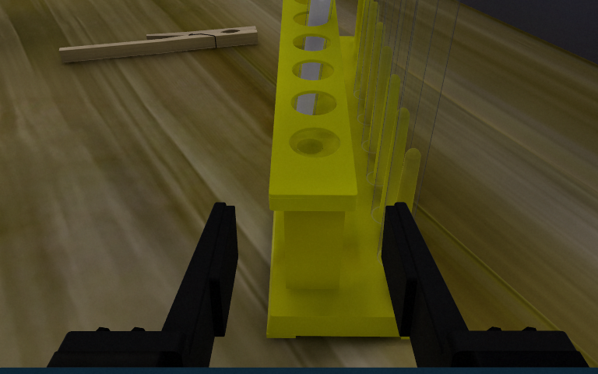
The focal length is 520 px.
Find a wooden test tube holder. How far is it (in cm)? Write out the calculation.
Pixel: (245, 38)
Endpoints: (59, 52), (257, 34)
Span in the image = sqrt((257 - 59)**2 + (52 - 34)**2) = 199 px
True span ~ 17.4 cm
Distance from the camera = focal length * true span / span in the image = 520 * 17.4 / 199 = 45.5 cm
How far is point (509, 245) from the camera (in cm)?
29.8
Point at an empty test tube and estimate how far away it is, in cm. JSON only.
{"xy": [434, 64], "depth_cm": 19.1}
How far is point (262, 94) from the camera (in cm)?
42.2
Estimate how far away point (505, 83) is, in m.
0.435
